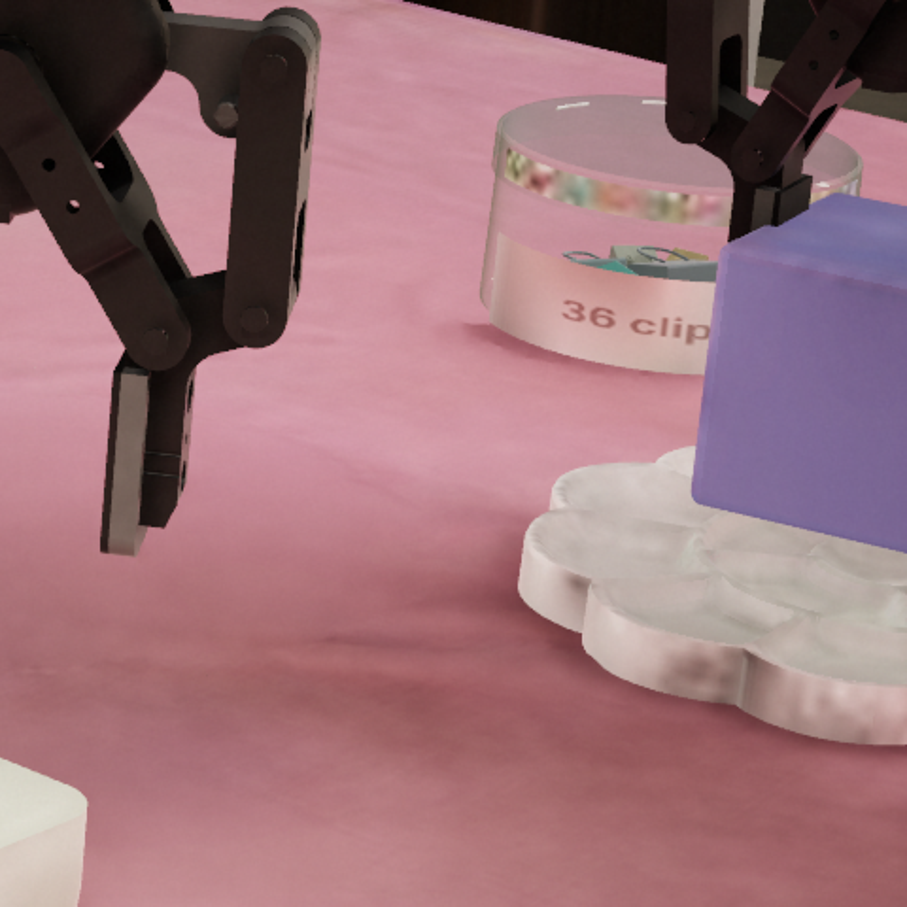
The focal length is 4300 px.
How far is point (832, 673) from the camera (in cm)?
101.0
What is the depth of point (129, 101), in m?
0.79
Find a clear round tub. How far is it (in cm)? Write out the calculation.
Location: (632, 308)
Edges: (578, 358), (613, 221)
Apparent size = √((613 - 578)² + (358 - 221)²) = 141 px
Physical size ≈ 4.3 cm
Distance from the camera = focal length · physical size / apparent size = 4300 · 4.3 / 141 = 131.1 cm
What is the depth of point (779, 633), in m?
1.01
